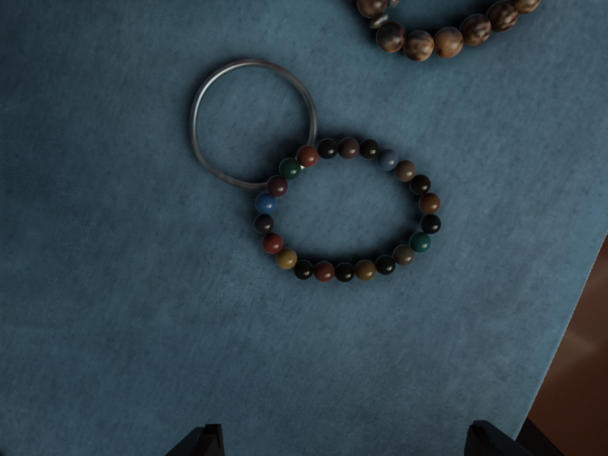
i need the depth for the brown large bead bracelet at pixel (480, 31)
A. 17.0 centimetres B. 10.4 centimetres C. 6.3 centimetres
A. 17.0 centimetres
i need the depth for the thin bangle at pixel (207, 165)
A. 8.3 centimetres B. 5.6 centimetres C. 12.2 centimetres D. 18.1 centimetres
D. 18.1 centimetres
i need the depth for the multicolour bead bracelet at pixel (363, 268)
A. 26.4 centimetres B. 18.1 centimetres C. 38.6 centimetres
B. 18.1 centimetres
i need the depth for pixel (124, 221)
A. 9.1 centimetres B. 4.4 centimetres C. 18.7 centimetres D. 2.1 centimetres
C. 18.7 centimetres
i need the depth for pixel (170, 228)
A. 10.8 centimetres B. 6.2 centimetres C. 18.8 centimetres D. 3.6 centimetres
C. 18.8 centimetres
